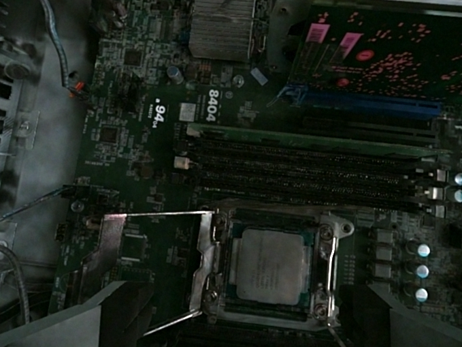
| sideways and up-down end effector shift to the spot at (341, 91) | right: 6.1 centimetres, up: 10.6 centimetres |
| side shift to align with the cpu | right: 0.2 centimetres |
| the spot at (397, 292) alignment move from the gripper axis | right: 9.7 centimetres, down: 2.3 centimetres |
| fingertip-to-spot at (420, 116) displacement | right: 11.5 centimetres, up: 9.1 centimetres, forward: 4.1 centimetres |
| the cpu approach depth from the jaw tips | 4.1 centimetres |
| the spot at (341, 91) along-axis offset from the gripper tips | 3.8 centimetres |
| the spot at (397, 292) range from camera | 12.5 centimetres |
